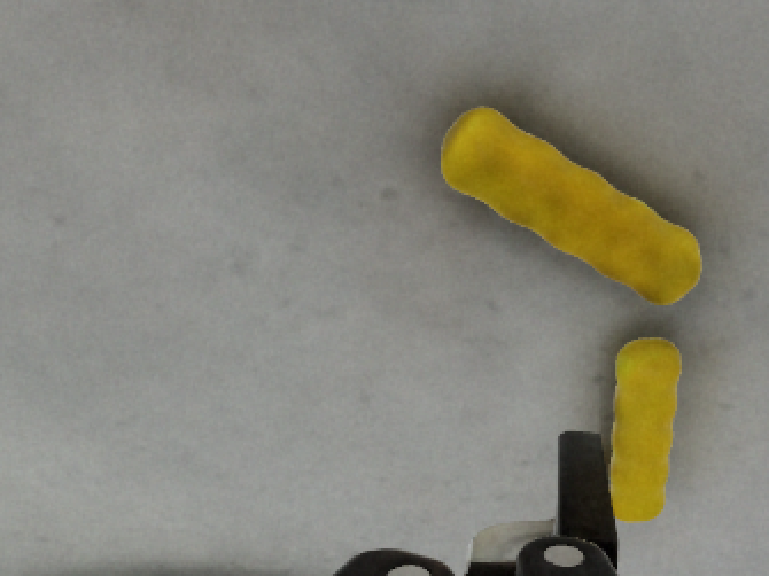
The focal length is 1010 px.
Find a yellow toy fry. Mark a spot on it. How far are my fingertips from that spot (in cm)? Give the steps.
Where the fingertips would meet: at (711, 492), depth ≈ 16.6 cm
Yellow toy fry: at (634, 448), depth ≈ 21.1 cm
Ahead = object depth - fingertip depth = 21.1 - 16.6 = 4.5 cm
Right of the fingertips ≈ -0.7 cm
Down from the fingertips ≈ 0.4 cm
Total distance = √(ahead² + right² + down²) = √(4.5² + (-0.7)² + 0.4²) = 4.6 cm
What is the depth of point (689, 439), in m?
0.227
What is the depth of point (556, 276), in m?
0.195
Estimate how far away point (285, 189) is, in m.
0.181
